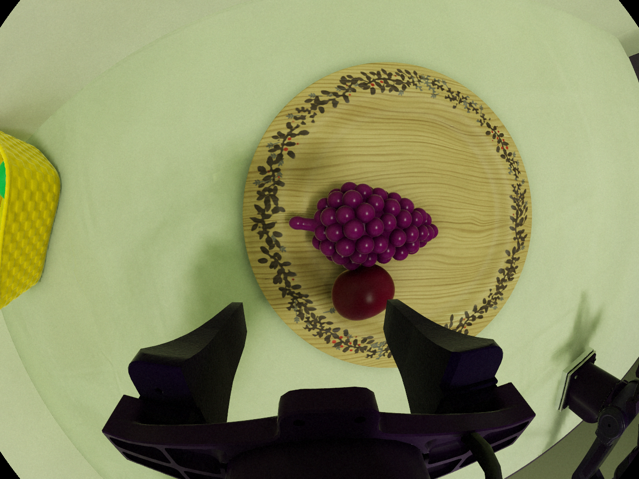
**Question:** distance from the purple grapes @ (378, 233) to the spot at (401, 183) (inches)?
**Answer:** About 3.2 inches apart.

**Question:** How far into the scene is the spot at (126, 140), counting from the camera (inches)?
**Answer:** Somewhere near 8.9 inches.

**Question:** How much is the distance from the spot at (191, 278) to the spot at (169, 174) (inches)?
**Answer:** Close to 4.3 inches.

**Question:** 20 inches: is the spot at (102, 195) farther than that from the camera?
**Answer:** no

